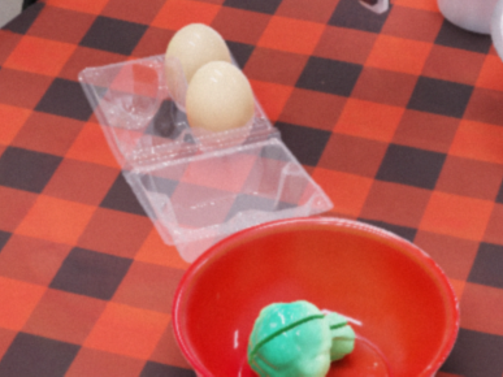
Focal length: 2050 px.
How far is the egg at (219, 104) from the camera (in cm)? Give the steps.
Physical span ≈ 4.4 cm
Edges: (212, 62), (224, 129)
Apparent span = √((224 - 212)² + (129 - 62)²) = 68 px
Depth = focal length × physical span / apparent span = 2050 × 4.4 / 68 = 132.6 cm
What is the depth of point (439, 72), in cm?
144.7
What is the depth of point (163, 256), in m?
1.279
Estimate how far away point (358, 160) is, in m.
1.363
